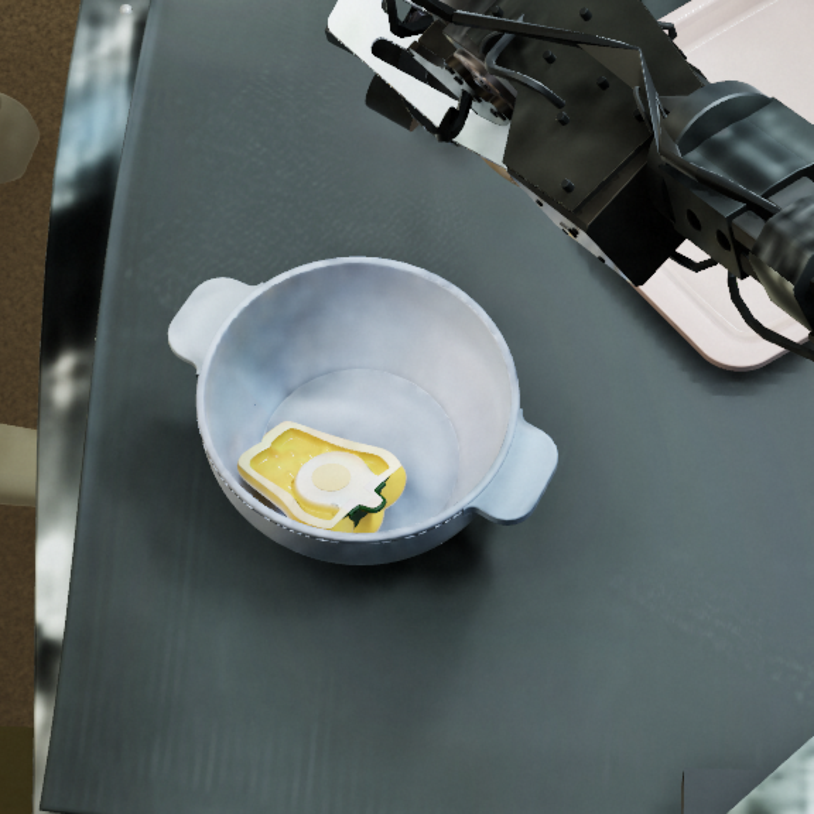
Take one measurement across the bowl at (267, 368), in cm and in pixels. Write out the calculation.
Actual span ≈ 12.1 cm
Edges: (205, 451), (511, 355)
Apparent span = √((511 − 205)² + (451 − 355)²) = 321 px
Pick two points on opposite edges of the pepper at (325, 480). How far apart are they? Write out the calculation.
Actual span ≈ 6.1 cm
Edges: (240, 455), (394, 501)
Apparent span = √((394 − 240)² + (501 − 455)²) = 161 px
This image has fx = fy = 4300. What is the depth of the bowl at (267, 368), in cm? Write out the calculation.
Depth = focal length × actual span ÷ apparent span = 4300 × 12.1 ÷ 321 = 162.1 cm
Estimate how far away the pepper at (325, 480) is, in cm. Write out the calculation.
Depth = focal length × actual span ÷ apparent span = 4300 × 6.1 ÷ 161 = 162.9 cm
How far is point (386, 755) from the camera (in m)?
1.600
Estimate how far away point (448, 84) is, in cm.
140.5
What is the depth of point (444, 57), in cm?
140.1
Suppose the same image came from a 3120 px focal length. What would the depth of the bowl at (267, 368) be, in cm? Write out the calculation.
Depth = focal length × actual span ÷ apparent span = 3120 × 12.1 ÷ 321 = 117.6 cm
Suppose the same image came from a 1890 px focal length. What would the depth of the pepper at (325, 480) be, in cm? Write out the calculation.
Depth = focal length × actual span ÷ apparent span = 1890 × 6.1 ÷ 161 = 71.6 cm
